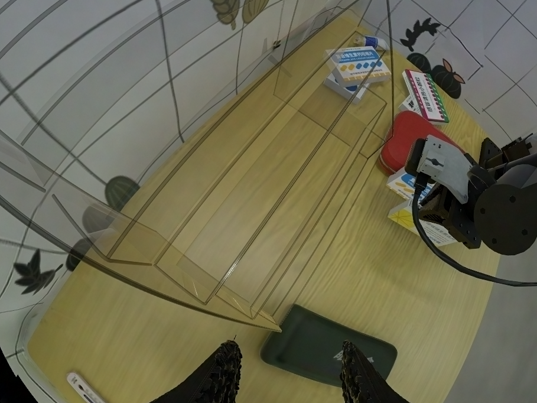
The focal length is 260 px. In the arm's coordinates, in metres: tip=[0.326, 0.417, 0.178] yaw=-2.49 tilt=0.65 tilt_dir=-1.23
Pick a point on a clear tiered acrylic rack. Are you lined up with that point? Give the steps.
Clear tiered acrylic rack: pixel (194, 36)
Where the gripper would land, going straight down: (261, 307)
Error right in the image: about -0.056 m
Error up in the image: about 0.143 m
Image right, in the arm's axes = (cos(yaw), sin(yaw)) = (cos(-2.49), sin(-2.49)) = (-0.795, -0.606)
Image up, in the arm's axes = (-sin(yaw), cos(yaw)) = (0.606, -0.795)
Move = error right * image right + error up * image up = -0.056 * (-0.795, -0.606) + 0.143 * (0.606, -0.795) = (0.131, -0.080) m
New position = tip + move = (0.326, 0.417) + (0.131, -0.080) = (0.457, 0.337) m
Distance to move = sqrt(0.131^2 + (-0.080)^2) = 0.153 m
Lined up (within 0.02 m)? 0.153 >= 0.02, so no
